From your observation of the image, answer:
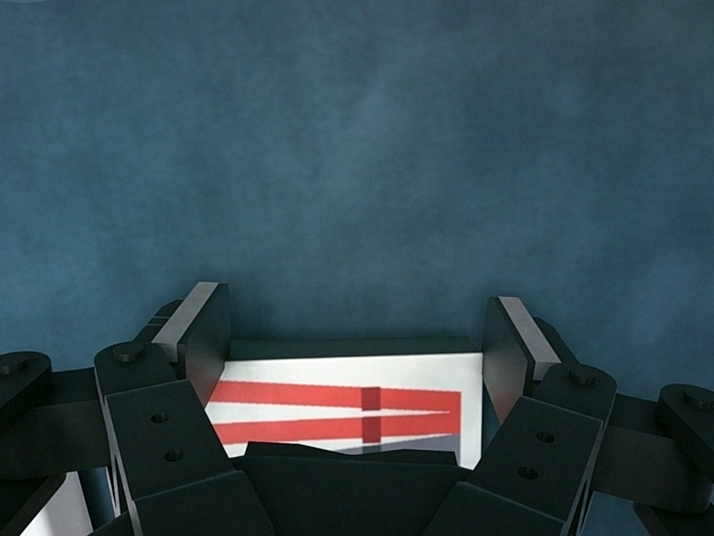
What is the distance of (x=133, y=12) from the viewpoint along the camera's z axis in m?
0.151

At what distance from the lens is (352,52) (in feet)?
0.502

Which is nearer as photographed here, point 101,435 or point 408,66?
point 101,435

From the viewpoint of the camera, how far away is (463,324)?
0.550 ft

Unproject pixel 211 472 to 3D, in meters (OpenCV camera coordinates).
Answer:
(-0.018, 0.025, 0.071)

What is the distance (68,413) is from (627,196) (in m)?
0.143

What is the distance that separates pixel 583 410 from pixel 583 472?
2.4cm

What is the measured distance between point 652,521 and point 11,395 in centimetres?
11.0

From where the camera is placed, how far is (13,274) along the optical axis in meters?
0.165

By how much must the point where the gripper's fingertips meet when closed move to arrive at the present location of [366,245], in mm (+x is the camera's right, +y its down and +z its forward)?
(3, -21, 10)

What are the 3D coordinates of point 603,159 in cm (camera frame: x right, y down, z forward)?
(6.6, -2.9, 15.8)

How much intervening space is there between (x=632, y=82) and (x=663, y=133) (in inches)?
0.63

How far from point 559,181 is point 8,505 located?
14.2cm

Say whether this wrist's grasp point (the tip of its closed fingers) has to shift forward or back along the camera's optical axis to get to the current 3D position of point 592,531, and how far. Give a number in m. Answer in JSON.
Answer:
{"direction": "forward", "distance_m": 0.027}

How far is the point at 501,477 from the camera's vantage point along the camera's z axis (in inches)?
2.88

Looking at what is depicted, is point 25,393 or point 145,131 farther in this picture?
point 145,131

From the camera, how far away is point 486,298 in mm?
166

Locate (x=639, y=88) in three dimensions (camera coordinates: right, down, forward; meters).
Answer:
(0.074, -0.047, 0.154)

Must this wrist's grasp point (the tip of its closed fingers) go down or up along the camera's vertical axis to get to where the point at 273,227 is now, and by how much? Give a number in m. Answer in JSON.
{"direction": "up", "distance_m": 0.026}

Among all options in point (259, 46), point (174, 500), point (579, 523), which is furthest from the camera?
point (259, 46)

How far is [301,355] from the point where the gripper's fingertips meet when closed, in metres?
0.016

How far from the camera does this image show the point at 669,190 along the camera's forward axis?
160mm

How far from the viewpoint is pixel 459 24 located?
0.152 metres

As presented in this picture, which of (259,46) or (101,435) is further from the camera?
(259,46)

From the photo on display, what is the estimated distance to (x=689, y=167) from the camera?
6.24 inches

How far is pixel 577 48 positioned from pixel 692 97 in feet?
0.109

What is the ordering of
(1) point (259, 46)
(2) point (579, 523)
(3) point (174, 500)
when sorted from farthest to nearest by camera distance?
(1) point (259, 46)
(2) point (579, 523)
(3) point (174, 500)
